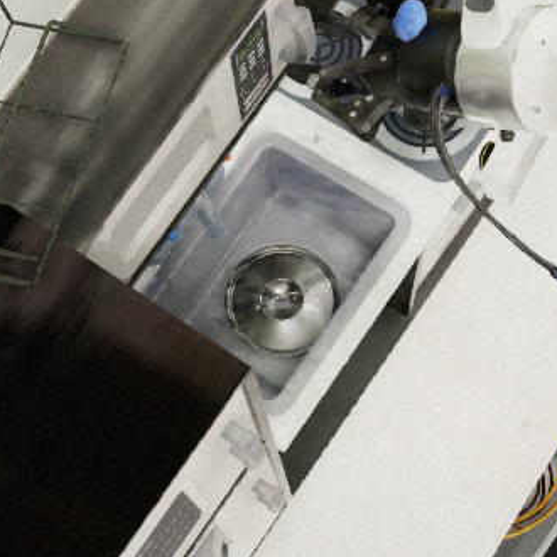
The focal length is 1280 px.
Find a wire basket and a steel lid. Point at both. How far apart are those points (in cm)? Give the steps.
Wire basket: pixel (86, 31), depth: about 94.6 cm
Steel lid: pixel (247, 287), depth: about 134.2 cm
Difference in the image plane: about 26.6 cm
Depth difference = 134.2 - 94.6 = 39.6 cm
Straight-line distance = sqrt(difference in the image plane^2 + depth difference^2) = sqrt(26.6^2 + 39.6^2) = 47.7 cm
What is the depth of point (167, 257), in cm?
130.3
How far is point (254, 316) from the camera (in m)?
1.330
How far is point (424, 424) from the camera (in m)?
1.716
